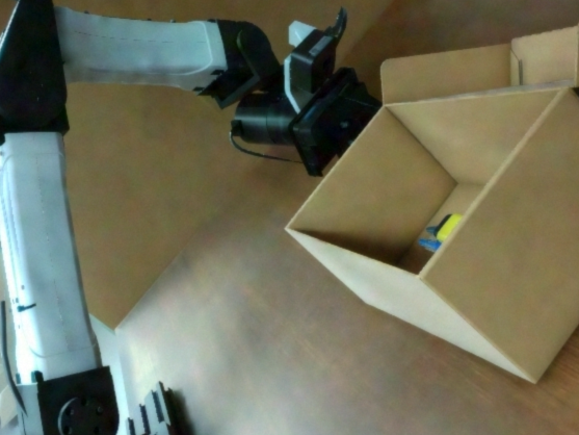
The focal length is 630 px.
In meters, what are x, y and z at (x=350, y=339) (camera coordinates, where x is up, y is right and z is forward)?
(-0.101, 0.049, 0.524)

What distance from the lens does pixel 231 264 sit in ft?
2.735

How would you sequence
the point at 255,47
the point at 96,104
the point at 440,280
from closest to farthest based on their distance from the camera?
the point at 440,280 < the point at 255,47 < the point at 96,104

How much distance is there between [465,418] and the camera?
1.272ft

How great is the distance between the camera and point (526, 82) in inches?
21.99

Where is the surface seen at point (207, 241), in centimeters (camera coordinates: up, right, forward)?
(-3.8, -13.0, 97.4)

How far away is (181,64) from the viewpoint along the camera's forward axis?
0.607m

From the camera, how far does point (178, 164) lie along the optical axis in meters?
1.022

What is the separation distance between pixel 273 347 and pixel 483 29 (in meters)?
0.429

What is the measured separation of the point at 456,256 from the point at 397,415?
0.145 m

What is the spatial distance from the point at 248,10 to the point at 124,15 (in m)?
0.202

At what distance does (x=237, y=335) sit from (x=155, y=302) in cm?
32.6

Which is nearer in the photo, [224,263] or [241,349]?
[241,349]

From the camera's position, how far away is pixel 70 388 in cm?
45.7

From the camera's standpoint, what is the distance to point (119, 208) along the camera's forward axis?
1.003 m

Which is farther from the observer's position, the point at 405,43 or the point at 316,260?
the point at 405,43

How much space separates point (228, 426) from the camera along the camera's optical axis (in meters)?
0.574

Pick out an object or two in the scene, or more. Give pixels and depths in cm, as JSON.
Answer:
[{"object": "brown cardboard box", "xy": [469, 154], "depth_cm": 49.8}]
